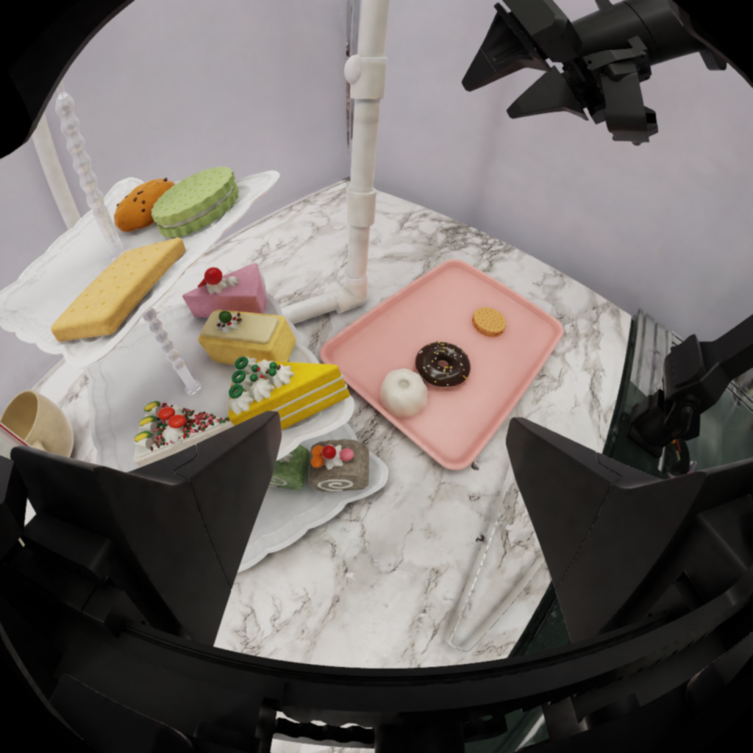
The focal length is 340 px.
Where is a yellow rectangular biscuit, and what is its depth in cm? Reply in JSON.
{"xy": [117, 282], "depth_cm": 10.0}
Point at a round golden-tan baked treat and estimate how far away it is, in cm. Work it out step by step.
Pixel: (487, 315)
Edges: (473, 314), (504, 329)
Span in pixels = √((504 - 473)² + (329 - 314)²) = 34 px
Physical span ≈ 4.9 cm
Depth = focal length × physical span / span in pixels = 340 × 4.9 / 34 = 49.0 cm
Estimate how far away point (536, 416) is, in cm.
39.3
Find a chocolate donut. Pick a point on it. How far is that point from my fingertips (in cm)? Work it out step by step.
Where the fingertips would meet: pixel (396, 431), depth ≈ 11.1 cm
Chocolate donut: pixel (455, 357), depth ≈ 41.1 cm
Ahead = object depth - fingertip depth = 41.1 - 11.1 = 30.0 cm
Right of the fingertips ≈ 9.0 cm
Down from the fingertips ≈ -4.1 cm
Distance = √(ahead² + right² + down²) = √(30.0² + 9.0² + (-4.1)²) = 31.6 cm
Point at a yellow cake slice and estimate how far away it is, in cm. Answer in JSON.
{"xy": [260, 382], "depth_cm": 19.2}
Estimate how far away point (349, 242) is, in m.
0.400
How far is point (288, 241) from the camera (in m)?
0.579
